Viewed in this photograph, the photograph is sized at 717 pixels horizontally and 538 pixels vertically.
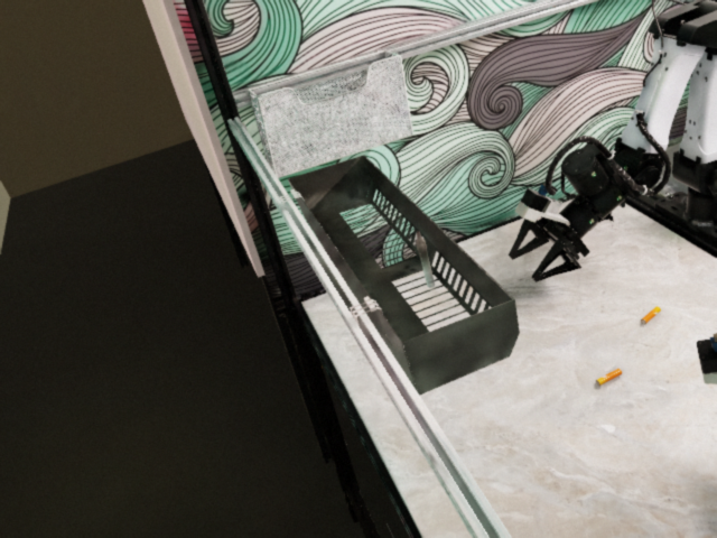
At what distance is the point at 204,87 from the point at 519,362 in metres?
0.70

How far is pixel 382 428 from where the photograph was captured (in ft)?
3.40

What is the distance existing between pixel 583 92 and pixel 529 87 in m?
0.14

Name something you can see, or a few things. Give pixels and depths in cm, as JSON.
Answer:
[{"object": "hanging mesh basket", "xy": [268, 148], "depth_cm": 115.6}]

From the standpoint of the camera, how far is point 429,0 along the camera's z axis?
1.23 metres

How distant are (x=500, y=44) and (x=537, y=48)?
0.09 meters

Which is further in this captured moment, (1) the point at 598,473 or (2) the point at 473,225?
(2) the point at 473,225

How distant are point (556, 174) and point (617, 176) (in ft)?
1.29

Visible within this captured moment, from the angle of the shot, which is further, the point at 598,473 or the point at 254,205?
the point at 254,205

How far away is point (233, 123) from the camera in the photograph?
114.3cm

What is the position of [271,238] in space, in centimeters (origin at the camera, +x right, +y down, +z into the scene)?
(-16.9, -6.0, 131.4)

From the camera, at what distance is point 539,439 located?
963mm

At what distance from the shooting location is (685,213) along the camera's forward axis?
4.222 feet

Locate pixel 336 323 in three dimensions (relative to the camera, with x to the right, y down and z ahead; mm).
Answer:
(-41, 102, 1269)

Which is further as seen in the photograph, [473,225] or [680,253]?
[473,225]

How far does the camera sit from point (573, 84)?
1.43 meters

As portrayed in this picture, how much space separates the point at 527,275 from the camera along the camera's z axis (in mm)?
1276

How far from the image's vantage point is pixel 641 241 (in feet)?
4.24
